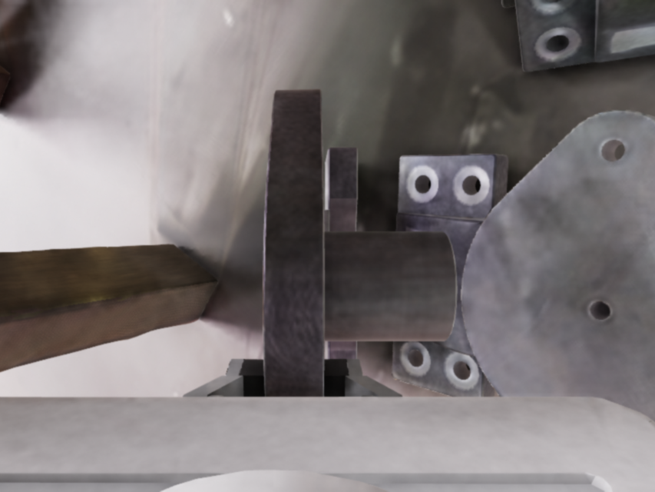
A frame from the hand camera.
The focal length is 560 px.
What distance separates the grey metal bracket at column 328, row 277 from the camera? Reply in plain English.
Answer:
From where the picture was taken, the grey metal bracket at column 328, row 277 is about 229 millimetres away.
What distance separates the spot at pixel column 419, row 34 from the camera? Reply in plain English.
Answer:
From where the picture was taken, the spot at pixel column 419, row 34 is about 353 millimetres away.
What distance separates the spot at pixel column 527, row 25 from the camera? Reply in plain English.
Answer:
From where the picture was taken, the spot at pixel column 527, row 25 is about 295 millimetres away.
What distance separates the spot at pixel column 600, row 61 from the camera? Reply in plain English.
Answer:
From where the picture was taken, the spot at pixel column 600, row 61 is about 304 millimetres away.
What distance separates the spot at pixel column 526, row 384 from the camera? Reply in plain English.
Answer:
From where the picture was taken, the spot at pixel column 526, row 384 is about 279 millimetres away.
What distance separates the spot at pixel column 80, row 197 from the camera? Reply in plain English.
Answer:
From where the picture was taken, the spot at pixel column 80, row 197 is about 482 millimetres away.
